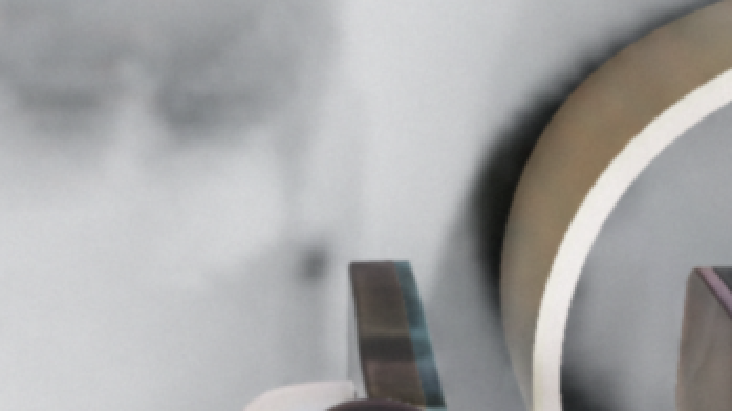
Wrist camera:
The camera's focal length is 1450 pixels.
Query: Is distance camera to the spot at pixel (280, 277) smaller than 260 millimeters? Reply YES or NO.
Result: YES.
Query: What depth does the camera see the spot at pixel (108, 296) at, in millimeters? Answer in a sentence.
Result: The depth at the spot at pixel (108, 296) is 181 millimeters.
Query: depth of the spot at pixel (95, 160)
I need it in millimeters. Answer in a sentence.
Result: From the lens, the spot at pixel (95, 160) is about 174 millimeters away.
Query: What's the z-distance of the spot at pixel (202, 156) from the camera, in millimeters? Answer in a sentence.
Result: Along the camera's viewing axis, the spot at pixel (202, 156) is 178 millimeters out.
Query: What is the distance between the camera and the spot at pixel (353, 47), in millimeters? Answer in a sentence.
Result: In this image, the depth of the spot at pixel (353, 47) is roughly 179 millimeters.
